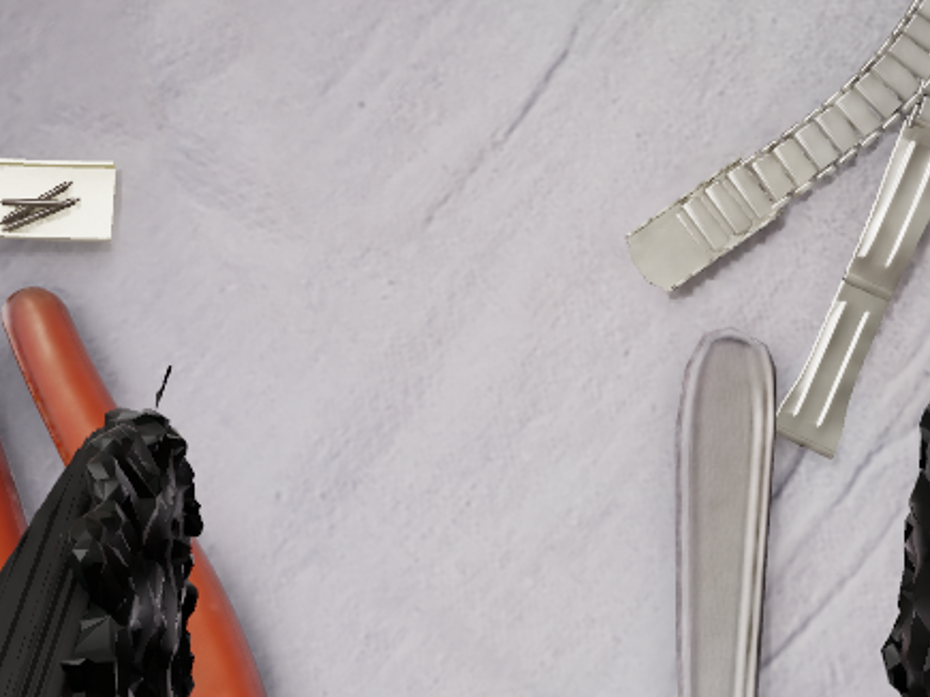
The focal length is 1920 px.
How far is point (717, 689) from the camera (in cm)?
32.2
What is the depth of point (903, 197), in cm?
34.1
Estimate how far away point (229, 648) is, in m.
0.317
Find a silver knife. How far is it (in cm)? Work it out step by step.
Pixel: (706, 612)
Edge pixels: (675, 577), (764, 577)
Apparent span = 764 − 675 = 89 px
Real span ≈ 1.5 cm
Depth = focal length × real span ÷ apparent span = 1920 × 1.5 ÷ 89 = 32.4 cm
